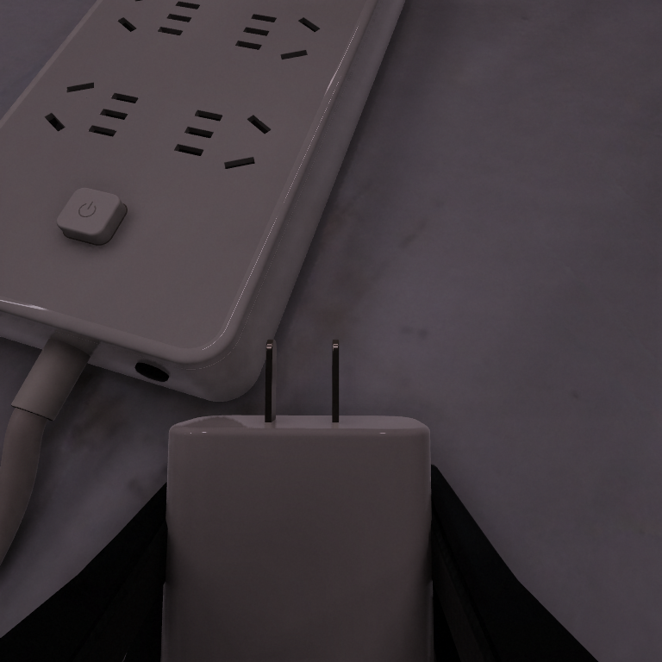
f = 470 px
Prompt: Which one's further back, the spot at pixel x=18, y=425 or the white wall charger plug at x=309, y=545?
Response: The spot at pixel x=18, y=425.

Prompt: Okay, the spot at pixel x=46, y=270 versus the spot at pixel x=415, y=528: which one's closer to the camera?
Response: The spot at pixel x=415, y=528.

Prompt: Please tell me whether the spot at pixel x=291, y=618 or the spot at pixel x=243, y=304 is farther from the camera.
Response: The spot at pixel x=243, y=304.

